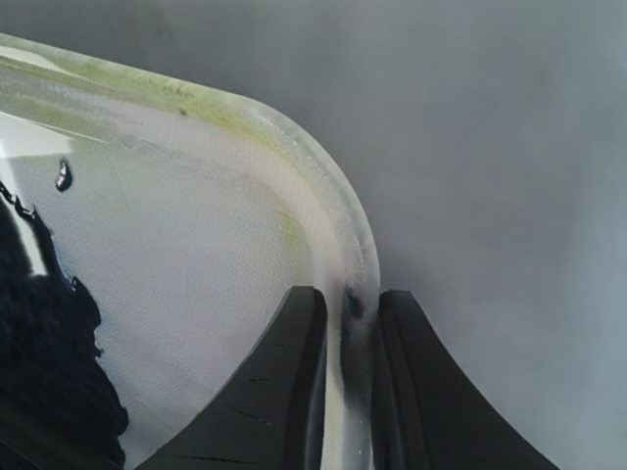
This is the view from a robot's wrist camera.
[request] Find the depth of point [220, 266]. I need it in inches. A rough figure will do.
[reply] 6in, roughly.
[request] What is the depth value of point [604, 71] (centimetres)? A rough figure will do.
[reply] Point [604, 71] sits about 12cm away.
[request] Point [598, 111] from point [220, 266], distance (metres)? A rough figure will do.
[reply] Close to 0.08m.
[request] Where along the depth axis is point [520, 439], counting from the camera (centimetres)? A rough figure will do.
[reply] 8cm.
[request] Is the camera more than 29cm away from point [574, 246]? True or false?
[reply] false
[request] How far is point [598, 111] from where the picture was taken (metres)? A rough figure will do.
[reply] 0.13m, roughly.
